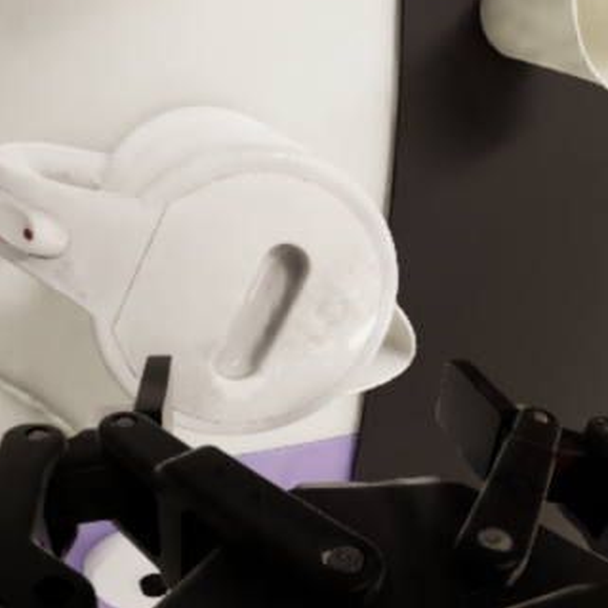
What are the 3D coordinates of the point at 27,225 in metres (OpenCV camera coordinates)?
(-0.090, -0.027, 0.158)

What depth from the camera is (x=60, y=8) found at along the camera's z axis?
25.6cm

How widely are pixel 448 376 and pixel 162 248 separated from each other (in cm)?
10.3

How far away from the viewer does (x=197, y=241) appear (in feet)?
0.583

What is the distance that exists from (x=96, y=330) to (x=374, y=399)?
0.966ft

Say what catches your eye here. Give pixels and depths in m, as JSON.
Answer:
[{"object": "paper cup", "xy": [532, 14], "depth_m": 0.270}, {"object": "white electric kettle", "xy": [256, 258], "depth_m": 0.184}]

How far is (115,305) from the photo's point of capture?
0.180 m

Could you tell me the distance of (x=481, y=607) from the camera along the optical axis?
69 mm

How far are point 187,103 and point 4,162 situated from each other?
0.524ft

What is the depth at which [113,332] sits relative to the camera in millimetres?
186

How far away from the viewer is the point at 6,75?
26.1 cm

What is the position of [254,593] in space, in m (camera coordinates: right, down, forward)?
(-0.006, 0.042, 0.069)

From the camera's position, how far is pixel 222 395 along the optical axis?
0.675 feet

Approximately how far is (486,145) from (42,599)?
0.389 meters

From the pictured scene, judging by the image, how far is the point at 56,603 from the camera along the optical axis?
63mm

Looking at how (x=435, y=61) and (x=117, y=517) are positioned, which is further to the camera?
(x=435, y=61)

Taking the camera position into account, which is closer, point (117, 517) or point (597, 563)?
point (597, 563)

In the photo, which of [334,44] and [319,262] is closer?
[319,262]
